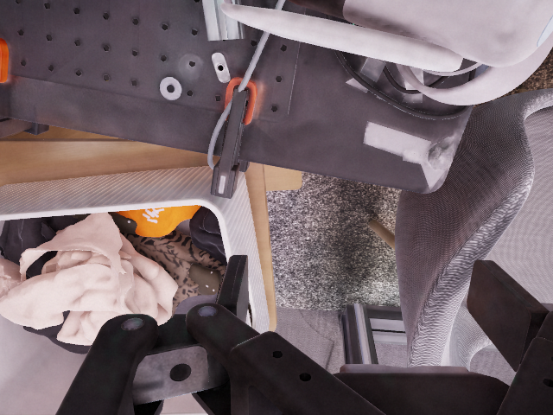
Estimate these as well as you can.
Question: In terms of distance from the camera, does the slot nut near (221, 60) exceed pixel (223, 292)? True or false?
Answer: True.

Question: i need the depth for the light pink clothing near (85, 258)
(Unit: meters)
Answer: 0.491 m.

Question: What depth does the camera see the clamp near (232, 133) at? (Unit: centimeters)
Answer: 35.1 cm.

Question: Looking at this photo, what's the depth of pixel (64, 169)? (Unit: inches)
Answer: 23.1 in.

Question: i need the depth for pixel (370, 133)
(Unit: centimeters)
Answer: 37.6 cm.

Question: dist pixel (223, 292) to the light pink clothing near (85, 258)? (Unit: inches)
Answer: 16.6 in.

